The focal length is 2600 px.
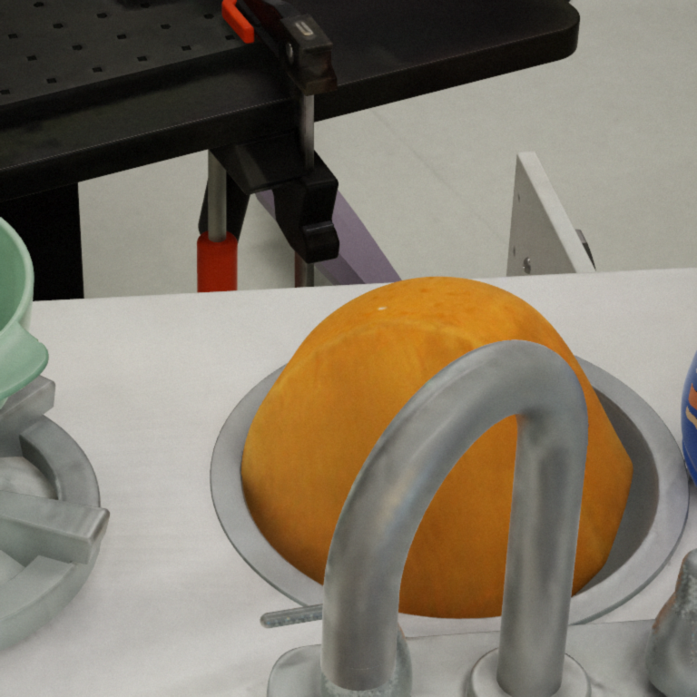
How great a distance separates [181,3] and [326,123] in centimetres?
133.4

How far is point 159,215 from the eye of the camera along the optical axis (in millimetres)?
2573

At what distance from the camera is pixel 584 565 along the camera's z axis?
852 mm

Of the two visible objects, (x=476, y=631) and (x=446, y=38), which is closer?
(x=476, y=631)

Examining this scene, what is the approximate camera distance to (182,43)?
1.35 meters

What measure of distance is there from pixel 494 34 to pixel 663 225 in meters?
1.22

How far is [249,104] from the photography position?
52.27 inches

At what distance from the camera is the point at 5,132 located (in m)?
1.30

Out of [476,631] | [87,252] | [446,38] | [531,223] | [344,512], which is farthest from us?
[87,252]

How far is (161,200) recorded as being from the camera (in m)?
2.60

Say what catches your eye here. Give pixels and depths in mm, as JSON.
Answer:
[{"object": "tap spout", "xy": [549, 495], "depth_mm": 721}]

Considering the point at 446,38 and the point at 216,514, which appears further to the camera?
the point at 446,38

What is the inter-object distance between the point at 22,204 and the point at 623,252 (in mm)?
1242

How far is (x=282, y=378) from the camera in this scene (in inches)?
33.99

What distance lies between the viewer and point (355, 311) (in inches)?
34.30

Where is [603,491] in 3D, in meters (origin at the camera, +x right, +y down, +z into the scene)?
(0.085, 0.048, 0.863)

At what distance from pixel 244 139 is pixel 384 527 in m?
0.70

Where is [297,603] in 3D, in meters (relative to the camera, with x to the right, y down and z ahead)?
(-0.016, 0.082, 0.831)
